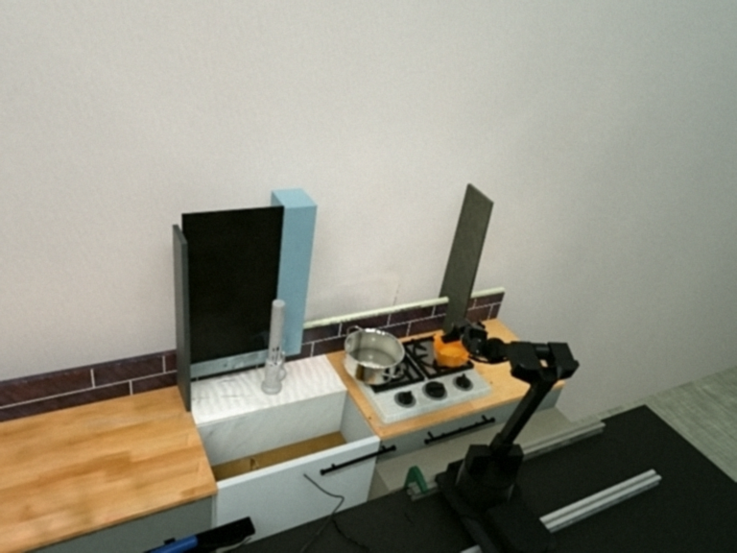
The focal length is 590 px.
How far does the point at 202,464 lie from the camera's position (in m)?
1.146

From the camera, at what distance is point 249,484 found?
3.742 feet

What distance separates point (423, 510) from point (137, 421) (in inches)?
23.88

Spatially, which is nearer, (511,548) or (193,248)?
(511,548)

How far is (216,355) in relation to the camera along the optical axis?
1289 millimetres

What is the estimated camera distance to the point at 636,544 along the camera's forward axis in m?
1.163

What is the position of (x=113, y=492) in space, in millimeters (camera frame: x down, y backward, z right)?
(391, -1065, -461)

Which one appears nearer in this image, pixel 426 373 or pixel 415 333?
pixel 426 373

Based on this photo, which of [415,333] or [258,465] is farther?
[415,333]

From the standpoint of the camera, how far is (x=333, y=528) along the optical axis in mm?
1092

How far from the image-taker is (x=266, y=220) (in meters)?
1.165

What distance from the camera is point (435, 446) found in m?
1.387

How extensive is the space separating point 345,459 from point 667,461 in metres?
0.755

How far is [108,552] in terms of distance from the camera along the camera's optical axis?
1.070 metres

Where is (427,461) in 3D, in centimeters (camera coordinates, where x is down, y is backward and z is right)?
(42.2, -134.6, 13.5)

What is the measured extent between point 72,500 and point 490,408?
909 millimetres

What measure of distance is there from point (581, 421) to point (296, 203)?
1833 millimetres
